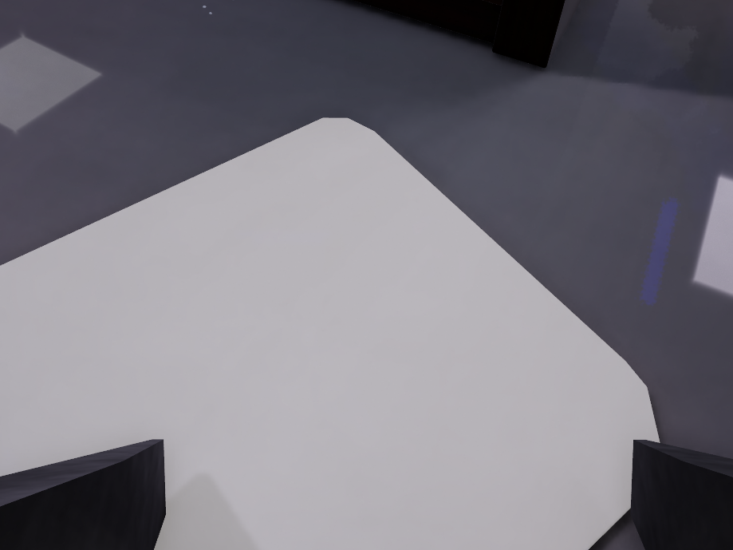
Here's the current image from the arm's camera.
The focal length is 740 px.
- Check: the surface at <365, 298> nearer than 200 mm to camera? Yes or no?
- Yes.
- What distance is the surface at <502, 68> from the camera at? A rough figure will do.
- 17 cm.
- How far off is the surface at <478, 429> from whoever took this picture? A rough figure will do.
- 11 cm.
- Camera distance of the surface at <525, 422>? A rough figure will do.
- 11 cm.
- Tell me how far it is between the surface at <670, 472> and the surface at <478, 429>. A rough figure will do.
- 3 cm.
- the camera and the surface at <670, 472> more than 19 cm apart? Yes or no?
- No.
